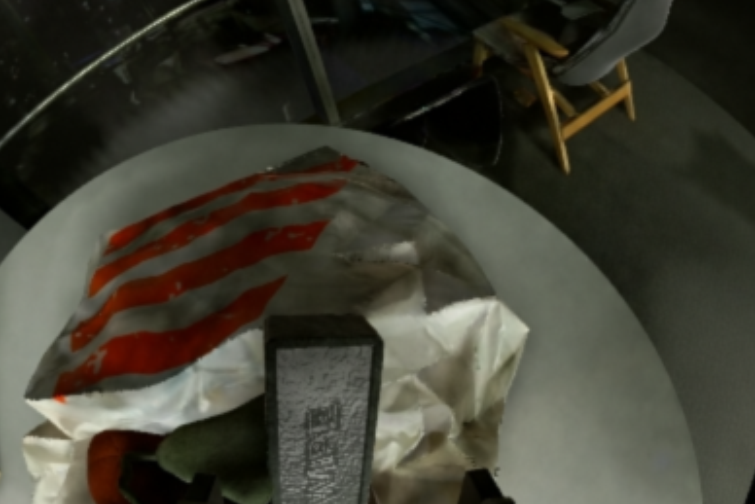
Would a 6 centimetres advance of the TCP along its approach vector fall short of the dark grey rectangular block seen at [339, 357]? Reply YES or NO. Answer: NO
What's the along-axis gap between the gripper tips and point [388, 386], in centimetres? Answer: 8.9 centimetres
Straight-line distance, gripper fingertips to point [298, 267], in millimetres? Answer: 134 millimetres
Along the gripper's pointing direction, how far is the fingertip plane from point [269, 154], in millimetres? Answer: 299 millimetres
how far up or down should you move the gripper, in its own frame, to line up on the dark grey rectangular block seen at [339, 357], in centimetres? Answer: 2.6 centimetres up
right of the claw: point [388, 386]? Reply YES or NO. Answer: YES
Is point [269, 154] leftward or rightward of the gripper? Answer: left
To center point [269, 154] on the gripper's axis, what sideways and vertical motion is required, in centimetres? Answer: 6.2 centimetres left, 13.9 centimetres up
